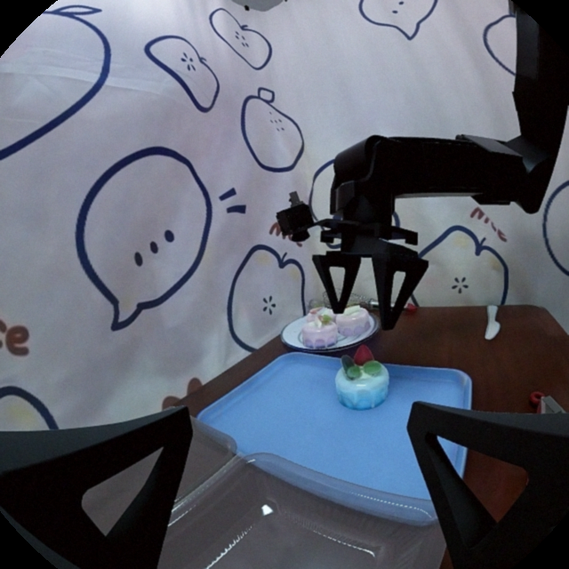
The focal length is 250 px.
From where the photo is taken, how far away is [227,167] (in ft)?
1.445

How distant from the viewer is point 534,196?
240 millimetres

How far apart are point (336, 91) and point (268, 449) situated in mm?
795

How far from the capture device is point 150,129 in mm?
252

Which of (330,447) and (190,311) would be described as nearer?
(330,447)

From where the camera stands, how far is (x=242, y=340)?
495 millimetres

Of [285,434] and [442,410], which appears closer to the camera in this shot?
[442,410]

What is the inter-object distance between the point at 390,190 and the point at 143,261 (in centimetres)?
33.1

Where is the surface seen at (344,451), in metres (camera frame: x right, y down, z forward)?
(0.060, 0.167, 0.207)

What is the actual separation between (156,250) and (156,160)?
133 millimetres

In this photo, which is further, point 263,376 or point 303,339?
point 303,339

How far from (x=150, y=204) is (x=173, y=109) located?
0.476 ft

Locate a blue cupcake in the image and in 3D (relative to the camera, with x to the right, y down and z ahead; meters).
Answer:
(363, 381), at (0.090, 0.112, 0.263)

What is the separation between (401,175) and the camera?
235 millimetres

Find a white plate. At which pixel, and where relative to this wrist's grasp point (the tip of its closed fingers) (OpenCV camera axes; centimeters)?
(292, 340), offset (1.0, 5.8, 40.1)

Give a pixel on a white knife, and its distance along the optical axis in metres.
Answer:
(492,309), 0.412 metres

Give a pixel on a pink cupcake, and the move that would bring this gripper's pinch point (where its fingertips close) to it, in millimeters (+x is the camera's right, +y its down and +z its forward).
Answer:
(324,339), offset (64, 43, 346)

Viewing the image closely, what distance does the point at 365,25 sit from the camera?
15.64 inches

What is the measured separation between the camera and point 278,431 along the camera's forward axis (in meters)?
0.255

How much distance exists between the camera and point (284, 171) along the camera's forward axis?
59.2 cm

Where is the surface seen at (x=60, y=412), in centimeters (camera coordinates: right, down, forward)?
(-25.7, 14.7, 17.8)
